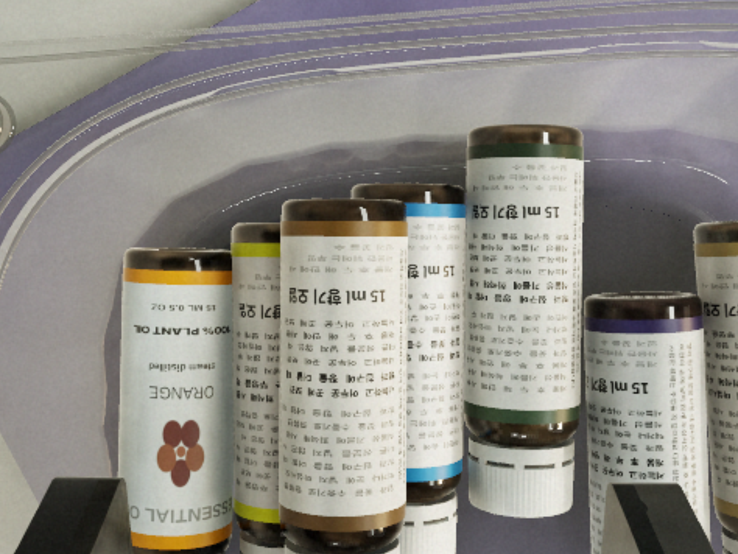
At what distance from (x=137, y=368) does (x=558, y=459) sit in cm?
8.5

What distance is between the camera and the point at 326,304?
0.179 metres

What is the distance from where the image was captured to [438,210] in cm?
19.8

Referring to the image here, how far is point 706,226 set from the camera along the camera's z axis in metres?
0.204

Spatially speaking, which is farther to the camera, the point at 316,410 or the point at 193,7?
the point at 193,7

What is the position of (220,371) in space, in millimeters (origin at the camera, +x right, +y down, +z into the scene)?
(-30, 19, 204)

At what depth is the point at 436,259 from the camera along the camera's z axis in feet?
0.650

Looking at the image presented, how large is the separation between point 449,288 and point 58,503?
0.110 meters

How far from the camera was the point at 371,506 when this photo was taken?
18.1 cm

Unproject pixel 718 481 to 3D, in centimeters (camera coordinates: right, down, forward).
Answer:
(7.1, 4.2, 20.7)

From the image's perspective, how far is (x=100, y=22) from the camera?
0.738 feet

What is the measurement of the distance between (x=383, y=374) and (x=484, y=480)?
0.038 meters

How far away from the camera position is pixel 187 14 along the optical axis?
224 millimetres

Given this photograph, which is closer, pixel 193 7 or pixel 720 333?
pixel 720 333

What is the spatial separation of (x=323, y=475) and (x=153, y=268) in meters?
0.054

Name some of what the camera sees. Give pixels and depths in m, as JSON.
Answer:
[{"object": "white bottle", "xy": [368, 308], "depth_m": 0.179}]

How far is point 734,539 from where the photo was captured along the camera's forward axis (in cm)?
20.6

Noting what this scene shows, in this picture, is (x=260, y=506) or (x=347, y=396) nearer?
(x=347, y=396)
